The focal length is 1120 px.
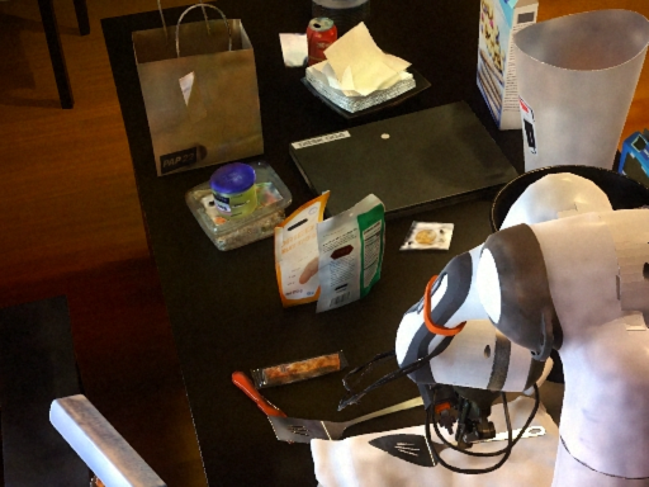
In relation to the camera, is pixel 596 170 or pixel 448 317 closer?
pixel 448 317

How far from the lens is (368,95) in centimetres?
234.5

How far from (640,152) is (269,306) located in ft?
2.347

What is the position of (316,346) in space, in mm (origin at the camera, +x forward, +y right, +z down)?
(1865, -14, 172)

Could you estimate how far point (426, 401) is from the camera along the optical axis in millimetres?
1450

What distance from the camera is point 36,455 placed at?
2111 mm

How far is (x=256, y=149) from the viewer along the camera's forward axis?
227.1 centimetres

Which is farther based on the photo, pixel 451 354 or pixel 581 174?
pixel 581 174

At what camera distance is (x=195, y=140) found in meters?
2.211

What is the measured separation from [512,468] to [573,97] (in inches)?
26.50

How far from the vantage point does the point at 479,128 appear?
2287 millimetres

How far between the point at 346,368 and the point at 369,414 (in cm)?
10.9

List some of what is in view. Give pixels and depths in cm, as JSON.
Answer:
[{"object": "brown paper bag", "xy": [208, 89], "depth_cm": 213.6}, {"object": "snack pouch", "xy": [339, 253], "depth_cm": 184.2}, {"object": "metal slotted spatula", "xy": [385, 440], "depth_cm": 160.4}, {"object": "white bin", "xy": [591, 56], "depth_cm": 210.3}]

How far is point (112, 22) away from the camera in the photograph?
8.973 ft

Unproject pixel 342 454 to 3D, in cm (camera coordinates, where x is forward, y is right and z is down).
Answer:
(165.2, 2.7, 31.2)

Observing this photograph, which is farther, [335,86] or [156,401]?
[156,401]

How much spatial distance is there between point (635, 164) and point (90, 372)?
152.8 cm

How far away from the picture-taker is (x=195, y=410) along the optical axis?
69.64 inches
